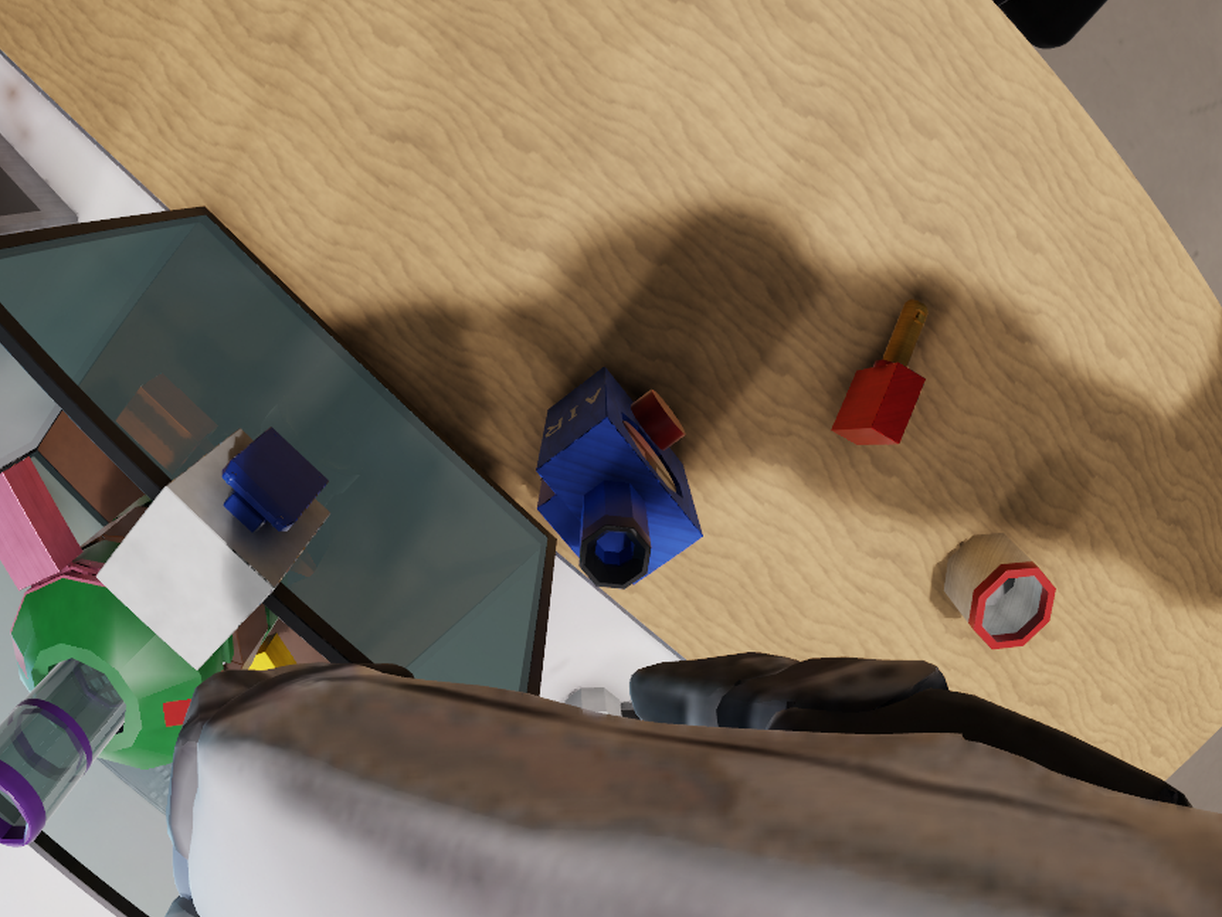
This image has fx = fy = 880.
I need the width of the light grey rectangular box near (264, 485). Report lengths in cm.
It's about 3.2 centimeters across.
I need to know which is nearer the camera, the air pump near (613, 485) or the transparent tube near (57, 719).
The transparent tube, I think.
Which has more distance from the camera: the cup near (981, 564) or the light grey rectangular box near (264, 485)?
The cup, I'd say.
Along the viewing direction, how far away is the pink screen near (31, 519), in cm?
Depth: 20.1 centimeters.
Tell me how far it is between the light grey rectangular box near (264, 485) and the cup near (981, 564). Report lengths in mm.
Roughly 277 millimeters in a straight line.
